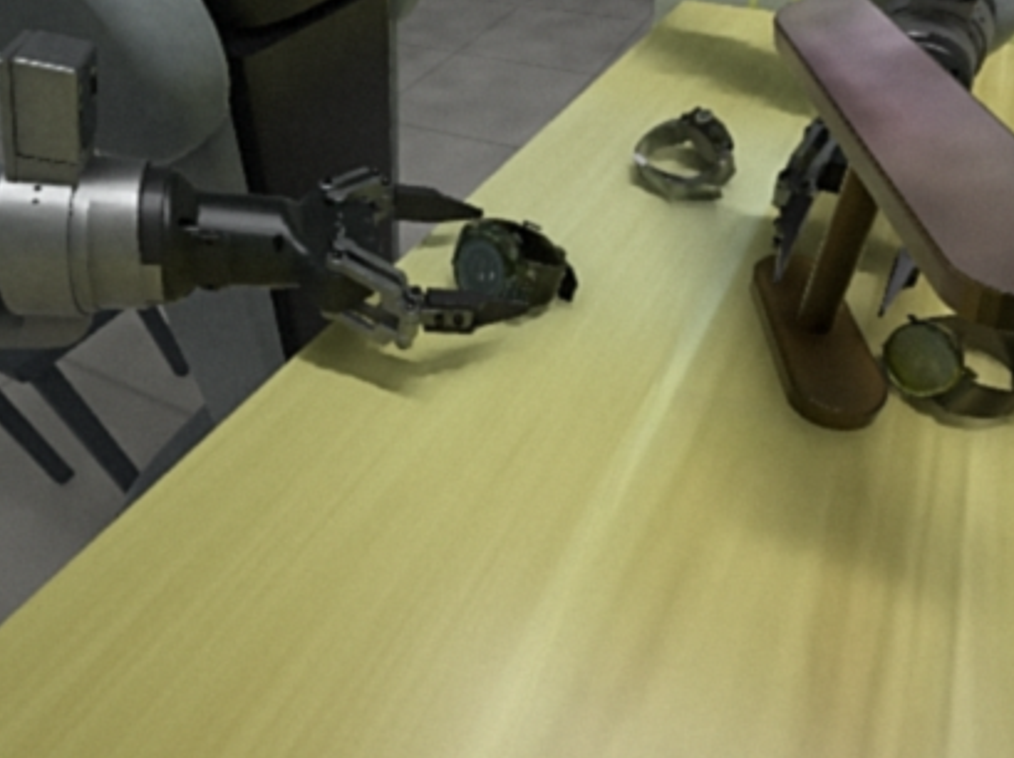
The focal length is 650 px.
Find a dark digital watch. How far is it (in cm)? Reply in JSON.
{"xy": [546, 273], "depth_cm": 37.4}
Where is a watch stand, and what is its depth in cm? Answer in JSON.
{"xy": [903, 117], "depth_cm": 25.5}
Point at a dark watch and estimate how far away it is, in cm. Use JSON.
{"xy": [923, 367], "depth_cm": 32.6}
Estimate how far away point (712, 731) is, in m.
0.230
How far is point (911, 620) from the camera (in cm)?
25.6
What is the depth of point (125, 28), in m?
0.317
